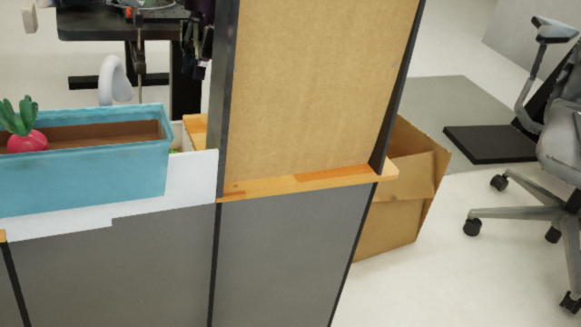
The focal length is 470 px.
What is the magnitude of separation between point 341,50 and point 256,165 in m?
0.26

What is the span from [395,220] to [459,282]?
0.29m

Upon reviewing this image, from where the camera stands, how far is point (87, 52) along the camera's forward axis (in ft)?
8.08

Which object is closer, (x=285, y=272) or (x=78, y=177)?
(x=78, y=177)

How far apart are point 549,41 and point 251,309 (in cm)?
106.1

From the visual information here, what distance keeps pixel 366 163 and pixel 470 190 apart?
1171 mm

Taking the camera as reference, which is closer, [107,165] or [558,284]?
[107,165]

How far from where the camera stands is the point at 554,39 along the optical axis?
128.8 centimetres

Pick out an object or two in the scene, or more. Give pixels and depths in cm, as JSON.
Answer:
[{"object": "gray faucet", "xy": [109, 88], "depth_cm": 71.2}, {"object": "office chair", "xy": [565, 164], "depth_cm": 130.3}]

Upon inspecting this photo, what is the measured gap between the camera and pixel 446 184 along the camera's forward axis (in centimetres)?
199.0

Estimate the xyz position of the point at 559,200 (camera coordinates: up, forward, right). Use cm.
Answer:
(-13.5, 172.4, 98.8)

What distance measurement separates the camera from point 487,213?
5.537 ft

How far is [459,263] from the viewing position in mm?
1617

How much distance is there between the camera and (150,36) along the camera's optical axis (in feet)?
3.44

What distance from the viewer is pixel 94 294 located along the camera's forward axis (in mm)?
858

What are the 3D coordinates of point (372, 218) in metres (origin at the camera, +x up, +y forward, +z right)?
(-0.174, 1.491, 0.261)

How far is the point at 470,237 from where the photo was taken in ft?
5.70

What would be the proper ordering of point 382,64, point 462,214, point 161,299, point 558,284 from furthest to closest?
point 462,214, point 558,284, point 161,299, point 382,64
